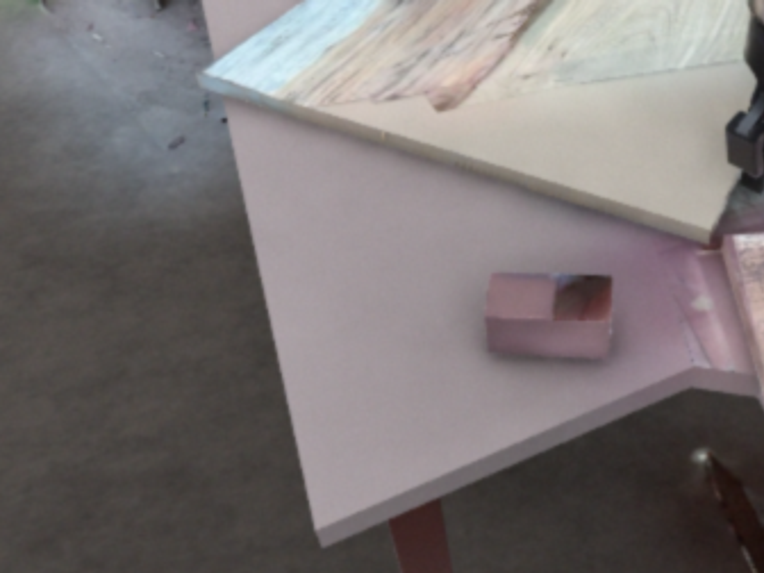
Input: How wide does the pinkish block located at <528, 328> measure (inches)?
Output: Around 2.6 inches, I'd say.
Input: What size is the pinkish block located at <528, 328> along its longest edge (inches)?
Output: Approximately 3.7 inches.
